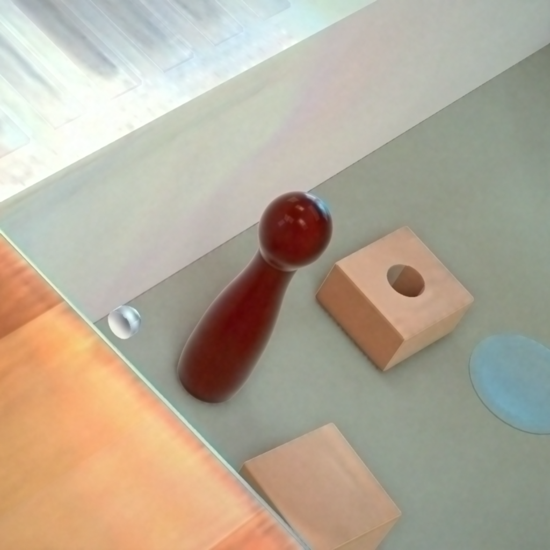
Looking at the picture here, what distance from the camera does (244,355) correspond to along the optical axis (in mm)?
551

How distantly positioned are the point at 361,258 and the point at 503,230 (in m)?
0.070

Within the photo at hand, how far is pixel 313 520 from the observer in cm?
51.9

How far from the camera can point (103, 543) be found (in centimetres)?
41.7

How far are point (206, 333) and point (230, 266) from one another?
0.171 ft

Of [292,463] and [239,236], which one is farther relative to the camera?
[239,236]

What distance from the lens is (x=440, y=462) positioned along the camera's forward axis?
58.5 cm

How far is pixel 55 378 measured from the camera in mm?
437

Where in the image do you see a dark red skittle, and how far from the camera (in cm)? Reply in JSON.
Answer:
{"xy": [218, 348], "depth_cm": 55.1}

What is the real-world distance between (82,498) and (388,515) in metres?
0.126

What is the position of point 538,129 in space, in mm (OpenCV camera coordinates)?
(82, -46, 685)

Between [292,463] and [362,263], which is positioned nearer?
[292,463]

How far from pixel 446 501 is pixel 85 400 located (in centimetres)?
16.8

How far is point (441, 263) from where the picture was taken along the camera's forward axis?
0.608 m

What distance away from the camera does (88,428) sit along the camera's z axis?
0.432 metres

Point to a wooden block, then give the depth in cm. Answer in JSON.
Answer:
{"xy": [391, 310], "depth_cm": 59.0}

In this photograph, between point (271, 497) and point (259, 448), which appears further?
point (259, 448)

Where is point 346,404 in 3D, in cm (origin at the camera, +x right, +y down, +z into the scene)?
(1.9, 3.5, 58.6)

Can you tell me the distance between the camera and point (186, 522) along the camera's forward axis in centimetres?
42.7
